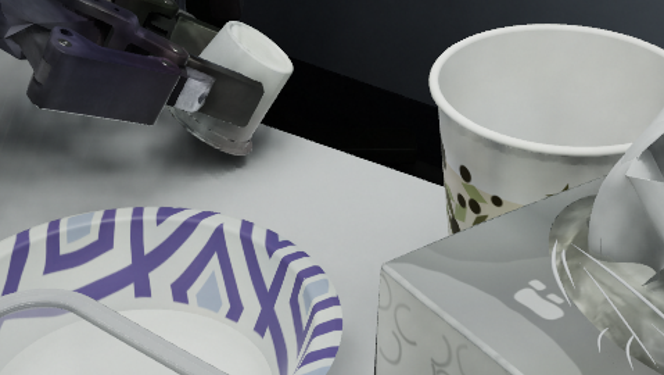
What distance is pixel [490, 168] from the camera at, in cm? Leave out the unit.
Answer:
38.3
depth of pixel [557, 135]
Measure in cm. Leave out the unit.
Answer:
45.3
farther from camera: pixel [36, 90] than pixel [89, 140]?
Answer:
No
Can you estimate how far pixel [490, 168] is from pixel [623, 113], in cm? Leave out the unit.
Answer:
8.0
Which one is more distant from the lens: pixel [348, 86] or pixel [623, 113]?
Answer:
pixel [348, 86]
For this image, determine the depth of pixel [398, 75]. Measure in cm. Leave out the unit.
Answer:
192.0
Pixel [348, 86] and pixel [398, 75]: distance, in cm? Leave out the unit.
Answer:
10.5
